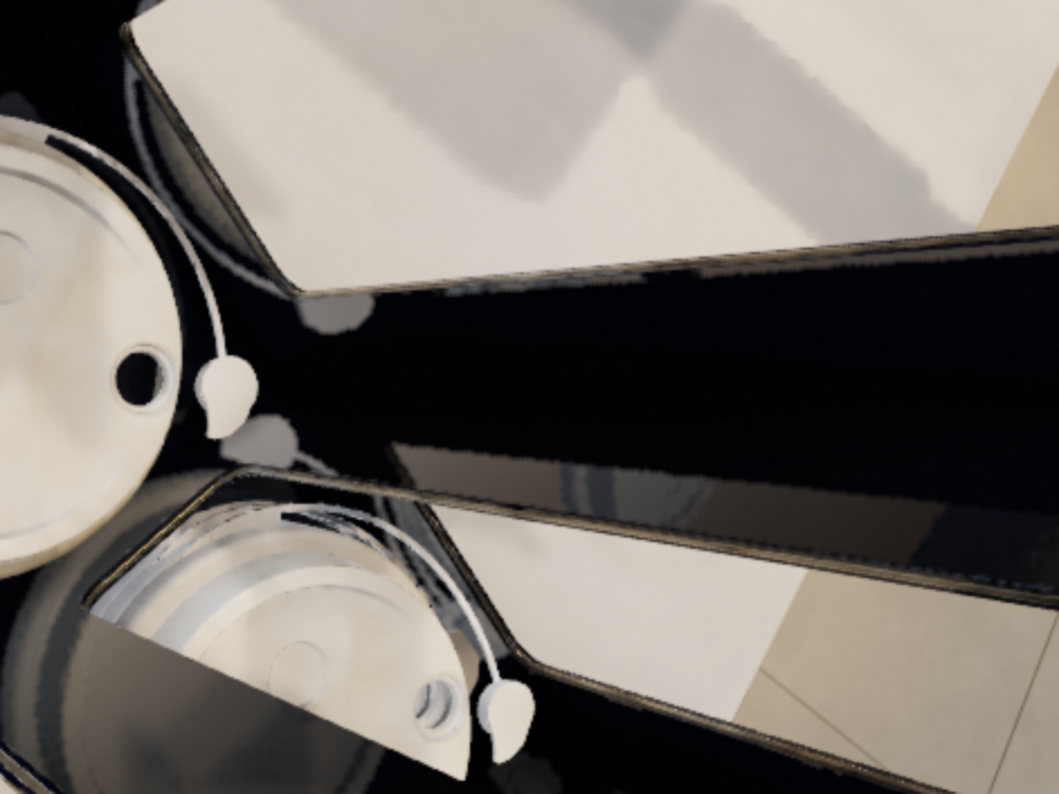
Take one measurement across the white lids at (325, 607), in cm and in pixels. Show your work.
Real span ≈ 8.4 cm
Edge pixels: (188, 545), (532, 700)
Apparent span = √((532 - 188)² + (700 - 545)²) = 377 px
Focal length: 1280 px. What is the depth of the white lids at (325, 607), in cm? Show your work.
Depth = focal length · real span / apparent span = 1280 · 8.4 / 377 = 28.5 cm
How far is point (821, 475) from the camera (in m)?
0.145
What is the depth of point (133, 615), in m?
0.250
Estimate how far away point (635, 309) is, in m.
0.178
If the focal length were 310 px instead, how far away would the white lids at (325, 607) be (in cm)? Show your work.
Depth = focal length · real span / apparent span = 310 · 8.4 / 377 = 6.9 cm
